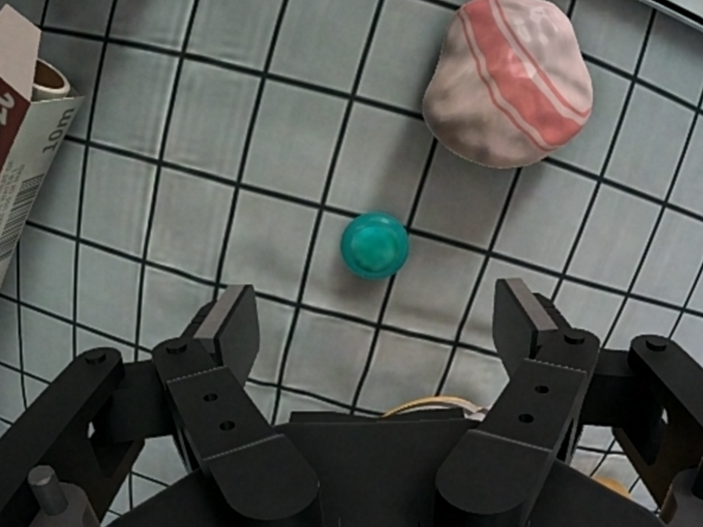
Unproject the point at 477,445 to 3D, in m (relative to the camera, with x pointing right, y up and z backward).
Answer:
(0.017, -0.025, -0.065)

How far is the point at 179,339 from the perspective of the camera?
0.363 feet

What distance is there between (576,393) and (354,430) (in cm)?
3.8

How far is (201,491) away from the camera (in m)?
0.070

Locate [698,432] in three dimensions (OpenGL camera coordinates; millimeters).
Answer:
(60, -31, -72)

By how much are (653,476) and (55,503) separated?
111 millimetres

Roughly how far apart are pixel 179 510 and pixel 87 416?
0.118ft

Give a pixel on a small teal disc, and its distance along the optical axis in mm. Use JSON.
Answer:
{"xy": [380, 258], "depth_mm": 213}

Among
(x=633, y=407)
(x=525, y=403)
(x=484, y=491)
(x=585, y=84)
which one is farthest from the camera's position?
(x=585, y=84)

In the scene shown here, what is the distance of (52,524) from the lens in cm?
6.7

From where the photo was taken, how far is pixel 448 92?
0.173 meters

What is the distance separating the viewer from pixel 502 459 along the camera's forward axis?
0.204ft

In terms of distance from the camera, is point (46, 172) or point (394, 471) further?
point (46, 172)

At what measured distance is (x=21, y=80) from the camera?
0.160m

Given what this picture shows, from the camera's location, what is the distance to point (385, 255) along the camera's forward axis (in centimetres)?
21.3

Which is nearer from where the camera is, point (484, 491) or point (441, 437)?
point (484, 491)

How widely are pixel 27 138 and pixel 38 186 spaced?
4.4cm

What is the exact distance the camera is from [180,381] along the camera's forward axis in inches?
3.46
